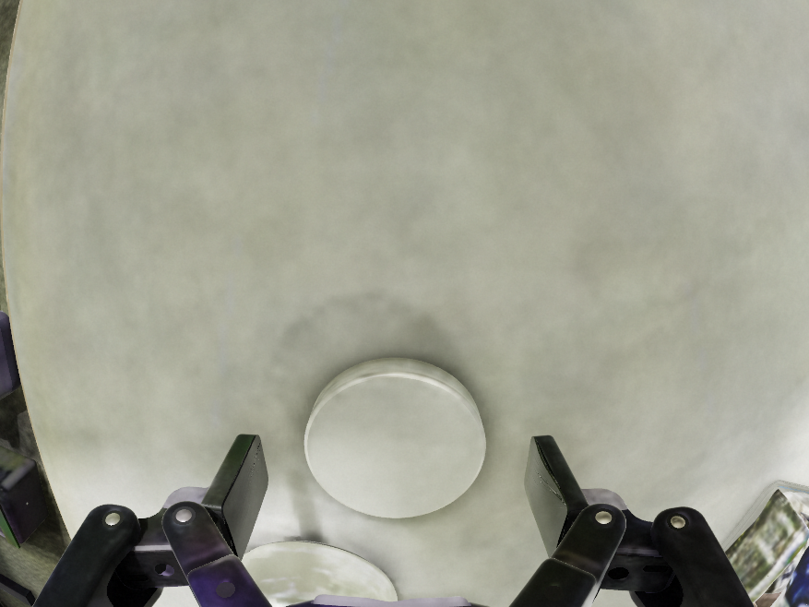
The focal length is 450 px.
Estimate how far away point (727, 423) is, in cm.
16.4
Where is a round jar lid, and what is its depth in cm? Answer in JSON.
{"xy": [424, 444], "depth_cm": 14.7}
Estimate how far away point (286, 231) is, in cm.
14.4
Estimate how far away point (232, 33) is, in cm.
12.9
